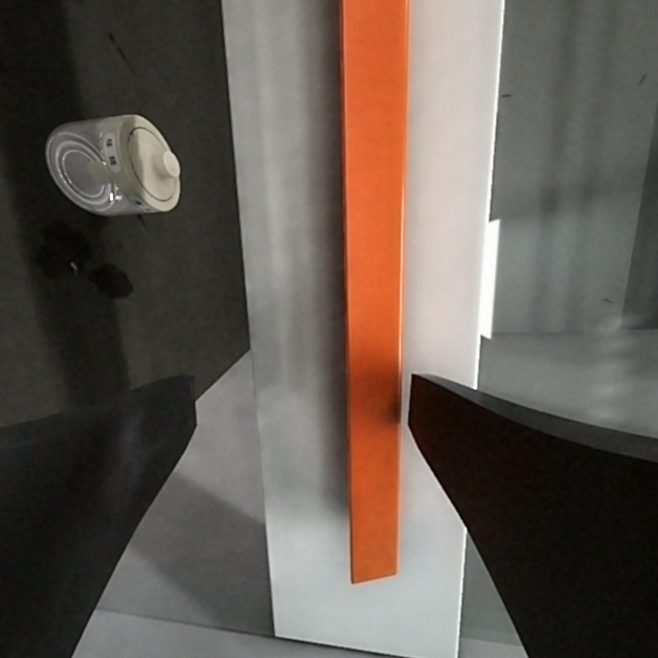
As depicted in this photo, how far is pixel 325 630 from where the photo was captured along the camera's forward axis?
16.3 cm

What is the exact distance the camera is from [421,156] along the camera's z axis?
9.9 cm

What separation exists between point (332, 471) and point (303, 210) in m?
0.13

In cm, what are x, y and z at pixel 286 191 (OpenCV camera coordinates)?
(-2.0, -6.0, 10.3)

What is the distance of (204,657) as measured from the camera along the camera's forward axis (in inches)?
6.50

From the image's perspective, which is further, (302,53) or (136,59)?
(136,59)

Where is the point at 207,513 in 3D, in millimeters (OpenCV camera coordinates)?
(-119, 170, 245)

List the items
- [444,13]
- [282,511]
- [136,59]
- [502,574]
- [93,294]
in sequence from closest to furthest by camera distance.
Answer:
[502,574] < [444,13] < [282,511] < [93,294] < [136,59]

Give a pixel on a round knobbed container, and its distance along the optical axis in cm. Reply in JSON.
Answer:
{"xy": [101, 152], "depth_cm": 17.7}

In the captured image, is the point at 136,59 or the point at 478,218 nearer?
the point at 478,218

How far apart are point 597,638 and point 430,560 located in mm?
128

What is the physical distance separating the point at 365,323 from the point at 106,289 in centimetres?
30.8

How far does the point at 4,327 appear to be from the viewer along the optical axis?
0.554 ft

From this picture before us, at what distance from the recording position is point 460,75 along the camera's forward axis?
93mm

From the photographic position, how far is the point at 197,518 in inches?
9.44

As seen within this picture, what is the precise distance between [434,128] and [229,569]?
0.996 feet

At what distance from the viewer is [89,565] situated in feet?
0.16

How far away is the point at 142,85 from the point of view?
28.9 centimetres
